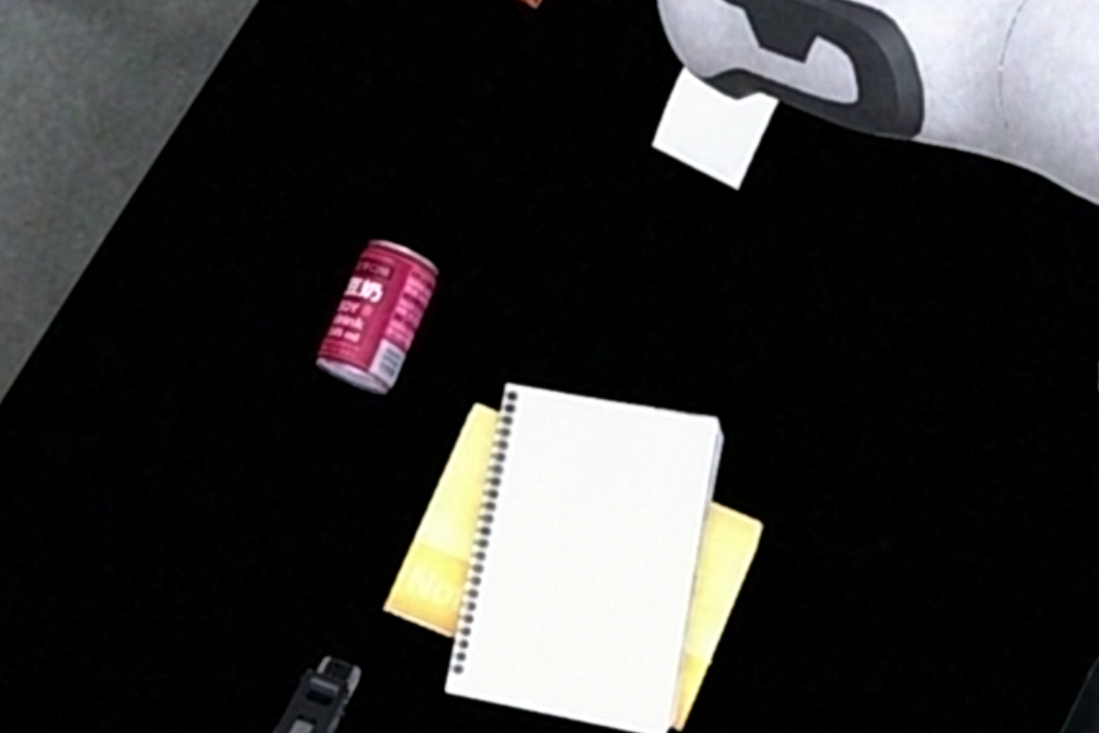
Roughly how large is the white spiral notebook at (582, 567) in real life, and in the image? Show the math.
Actual size: about 21.1 cm
Opposite edges: (558, 715), (611, 401)
Size in pixels = sqrt((611 - 558)^2 + (715 - 401)^2) = 318 px
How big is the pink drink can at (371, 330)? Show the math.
Actual size: about 9.8 cm
Opposite edges: (349, 383), (406, 248)
Size in pixels = sqrt((406 - 349)^2 + (383 - 248)^2) = 147 px
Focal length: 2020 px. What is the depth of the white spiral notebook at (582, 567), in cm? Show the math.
Depth = focal length * actual size / size in pixels = 2020 * 21.1 / 318 = 134.0 cm
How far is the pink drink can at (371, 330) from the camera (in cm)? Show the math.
Depth = focal length * actual size / size in pixels = 2020 * 9.8 / 147 = 134.7 cm
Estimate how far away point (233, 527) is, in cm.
131.0
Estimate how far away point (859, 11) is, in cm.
90.8
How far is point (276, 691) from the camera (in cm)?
130.0
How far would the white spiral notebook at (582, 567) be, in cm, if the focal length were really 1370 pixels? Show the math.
Depth = focal length * actual size / size in pixels = 1370 * 21.1 / 318 = 90.9 cm
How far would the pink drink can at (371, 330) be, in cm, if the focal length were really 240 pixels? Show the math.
Depth = focal length * actual size / size in pixels = 240 * 9.8 / 147 = 16.0 cm
